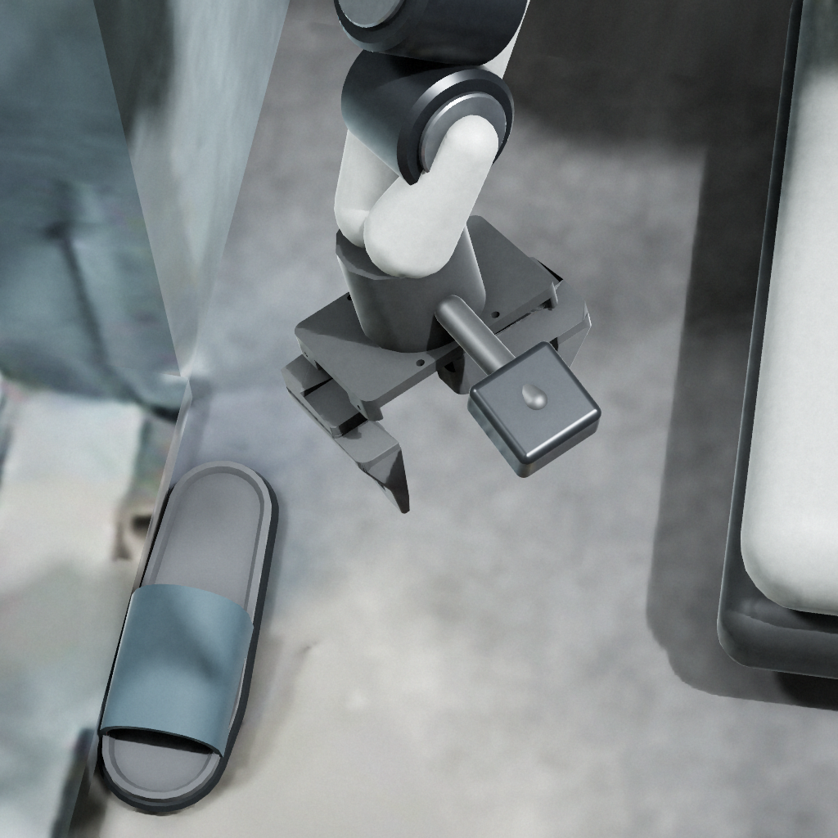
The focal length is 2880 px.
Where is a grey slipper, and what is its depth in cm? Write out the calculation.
Position in the image: (189, 705)
Endpoints: (150, 810), (233, 462)
Span in the image = sqrt((233 - 150)**2 + (810 - 462)**2) = 358 px
Actual span ~ 23.8 cm
Depth = focal length * actual span / span in the image = 2880 * 23.8 / 358 = 191.5 cm
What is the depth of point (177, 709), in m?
1.75
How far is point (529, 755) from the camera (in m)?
1.78
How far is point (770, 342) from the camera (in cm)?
171.1
